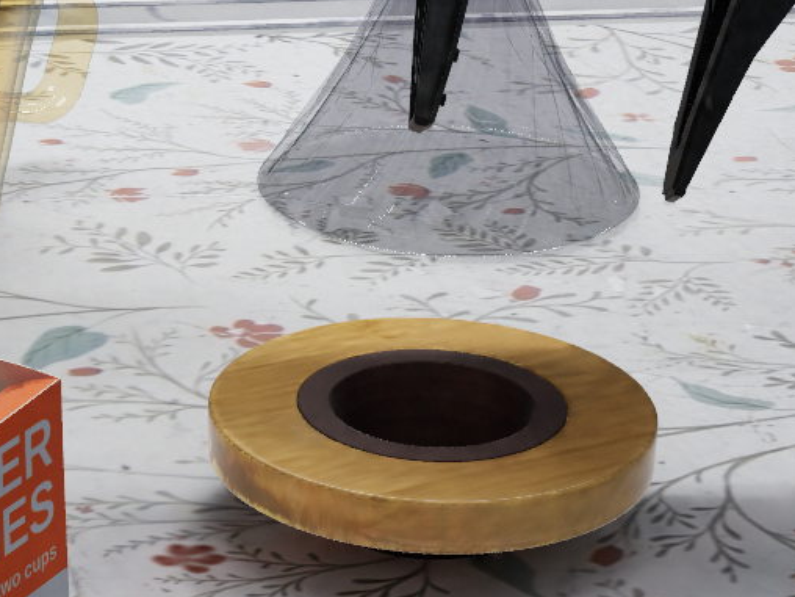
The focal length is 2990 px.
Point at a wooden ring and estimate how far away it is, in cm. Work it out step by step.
Location: (557, 469)
Edge pixels: (208, 428), (655, 448)
Size in the image = √((655 - 208)² + (448 - 428)²) = 447 px
Physical size ≈ 9.7 cm
Depth = focal length · physical size / size in the image = 2990 · 9.7 / 447 = 64.9 cm
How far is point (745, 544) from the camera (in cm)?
66.9
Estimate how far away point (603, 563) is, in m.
0.66
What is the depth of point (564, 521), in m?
0.63
